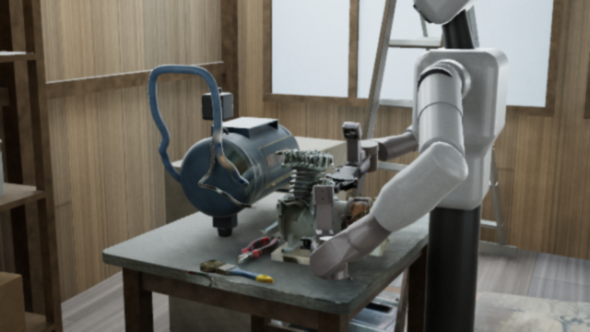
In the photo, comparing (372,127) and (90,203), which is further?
(90,203)

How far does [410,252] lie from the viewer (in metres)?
1.876

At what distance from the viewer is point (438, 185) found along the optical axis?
49.82 inches

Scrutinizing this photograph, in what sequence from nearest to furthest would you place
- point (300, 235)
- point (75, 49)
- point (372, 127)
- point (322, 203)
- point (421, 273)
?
1. point (322, 203)
2. point (300, 235)
3. point (421, 273)
4. point (372, 127)
5. point (75, 49)

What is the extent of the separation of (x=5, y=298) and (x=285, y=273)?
1.229 meters

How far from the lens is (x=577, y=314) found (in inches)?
125.27

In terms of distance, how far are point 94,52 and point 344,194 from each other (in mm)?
1378

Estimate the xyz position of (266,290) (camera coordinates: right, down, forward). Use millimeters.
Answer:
(-64, 283, 1609)

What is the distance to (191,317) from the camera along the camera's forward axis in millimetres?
2930

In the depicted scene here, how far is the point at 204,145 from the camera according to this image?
1.878 meters

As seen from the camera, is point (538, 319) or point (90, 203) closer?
point (538, 319)

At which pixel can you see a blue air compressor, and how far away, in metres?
(211,164), 1.831 metres

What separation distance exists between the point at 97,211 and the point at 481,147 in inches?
91.66

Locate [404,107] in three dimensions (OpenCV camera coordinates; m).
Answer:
(0.471, -0.252, 3.038)

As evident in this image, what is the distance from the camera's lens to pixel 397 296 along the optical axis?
3308 mm

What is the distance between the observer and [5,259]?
2.945m

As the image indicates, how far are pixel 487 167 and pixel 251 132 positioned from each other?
0.671 m

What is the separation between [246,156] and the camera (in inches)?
73.86
